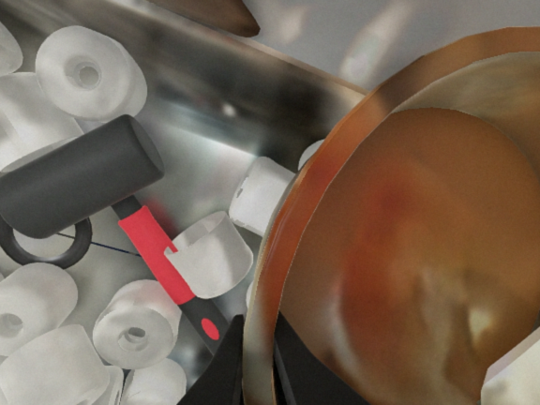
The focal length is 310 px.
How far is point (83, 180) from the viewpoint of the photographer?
202 mm

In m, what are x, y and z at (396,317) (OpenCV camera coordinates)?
(0.061, 0.056, 0.156)

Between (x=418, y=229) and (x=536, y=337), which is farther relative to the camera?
(x=418, y=229)

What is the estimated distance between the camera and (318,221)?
137mm

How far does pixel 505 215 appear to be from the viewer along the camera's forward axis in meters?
0.169

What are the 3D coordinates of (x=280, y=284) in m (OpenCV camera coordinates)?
(0.003, 0.022, 0.085)

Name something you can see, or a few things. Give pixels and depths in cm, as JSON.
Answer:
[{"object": "white cap", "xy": [80, 370], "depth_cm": 21.0}]

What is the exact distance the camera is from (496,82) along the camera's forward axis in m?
0.124

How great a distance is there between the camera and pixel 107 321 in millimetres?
228

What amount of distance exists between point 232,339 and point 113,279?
0.228m

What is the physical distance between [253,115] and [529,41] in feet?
0.592

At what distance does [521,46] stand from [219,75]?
0.483 ft

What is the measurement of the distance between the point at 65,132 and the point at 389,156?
0.201 meters

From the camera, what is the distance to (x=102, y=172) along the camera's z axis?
20.3cm

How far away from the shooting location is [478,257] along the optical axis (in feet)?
0.547

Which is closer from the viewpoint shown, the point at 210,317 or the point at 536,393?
the point at 536,393

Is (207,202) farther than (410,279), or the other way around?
(207,202)

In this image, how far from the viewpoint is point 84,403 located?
0.737 ft
